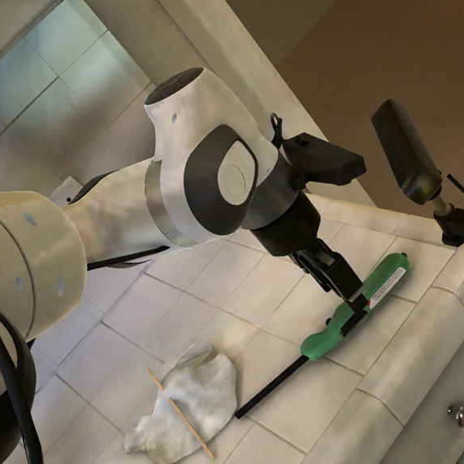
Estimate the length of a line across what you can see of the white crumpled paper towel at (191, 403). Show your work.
Real span ≈ 15.9 cm
Opposite edges: (148, 455), (228, 360)
Span in the image = √((228 − 148)² + (455 − 360)²) = 124 px
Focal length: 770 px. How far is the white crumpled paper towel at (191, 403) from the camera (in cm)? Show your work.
Distance = focal length × real span / span in the image = 770 × 15.9 / 124 = 98.7 cm
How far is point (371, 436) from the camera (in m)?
0.872
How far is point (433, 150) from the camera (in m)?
2.788
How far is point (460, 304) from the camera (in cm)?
92.7
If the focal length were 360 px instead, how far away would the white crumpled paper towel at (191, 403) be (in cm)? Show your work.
Distance = focal length × real span / span in the image = 360 × 15.9 / 124 = 46.2 cm
